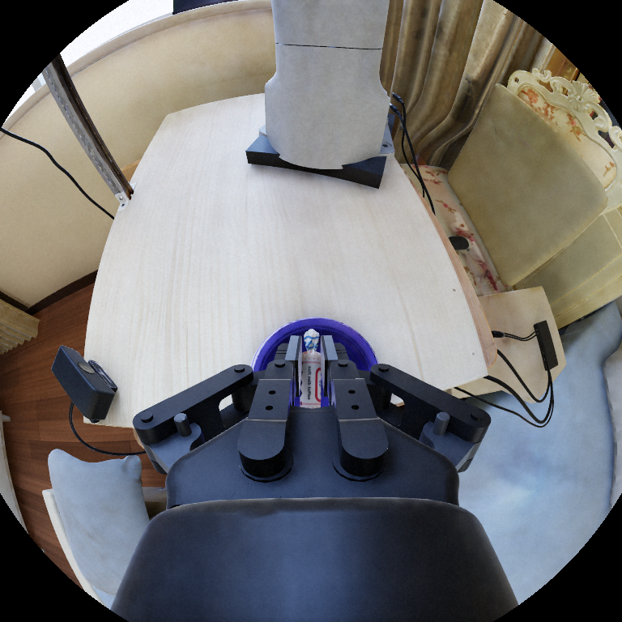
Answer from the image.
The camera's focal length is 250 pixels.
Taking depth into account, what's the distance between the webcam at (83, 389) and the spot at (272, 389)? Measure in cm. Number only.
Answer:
17.7
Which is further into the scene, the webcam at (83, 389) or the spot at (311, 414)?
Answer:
webcam at (83, 389)
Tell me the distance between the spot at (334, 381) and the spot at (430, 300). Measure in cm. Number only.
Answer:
16.4
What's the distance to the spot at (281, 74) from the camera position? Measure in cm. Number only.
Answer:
16.8
